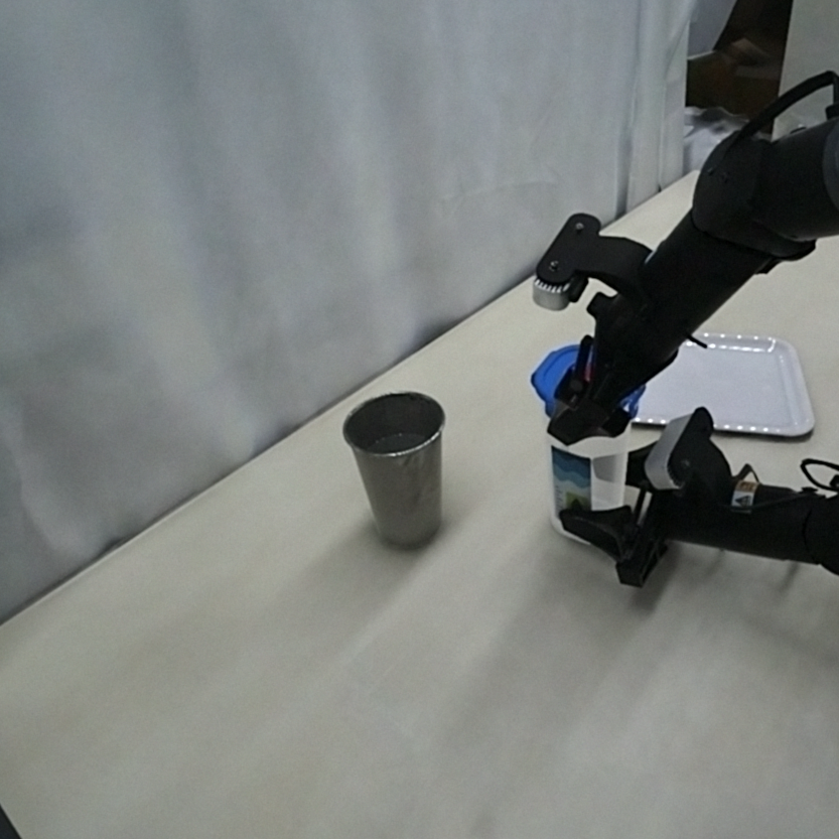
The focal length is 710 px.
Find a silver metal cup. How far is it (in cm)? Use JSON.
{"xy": [394, 455], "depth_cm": 57.7}
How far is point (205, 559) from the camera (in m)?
0.652
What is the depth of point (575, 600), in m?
0.599
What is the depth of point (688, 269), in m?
0.432
